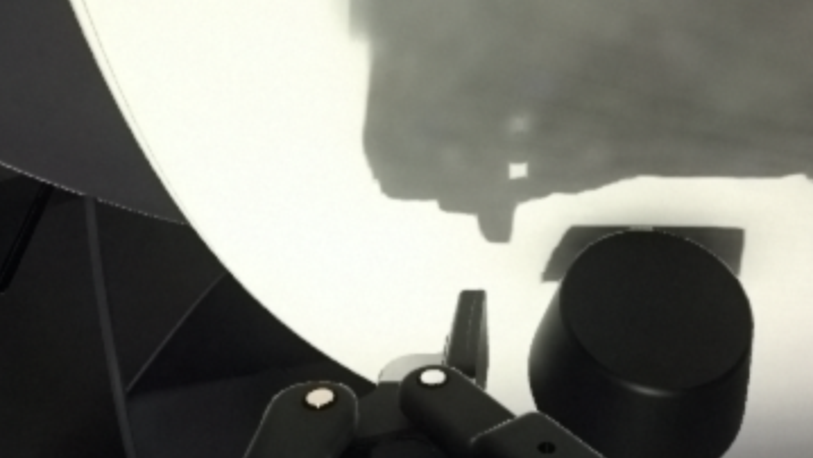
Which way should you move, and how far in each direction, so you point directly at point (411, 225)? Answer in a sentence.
Translate 6.5 cm left and 1.7 cm up.
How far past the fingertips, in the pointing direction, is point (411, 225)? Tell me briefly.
Looks like 1.1 cm.
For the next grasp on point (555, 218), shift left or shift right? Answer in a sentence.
That's left.
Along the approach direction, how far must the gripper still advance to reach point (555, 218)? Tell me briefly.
Something like 0.7 cm.
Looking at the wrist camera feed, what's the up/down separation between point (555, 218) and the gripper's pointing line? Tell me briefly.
Should be 2.1 cm up.
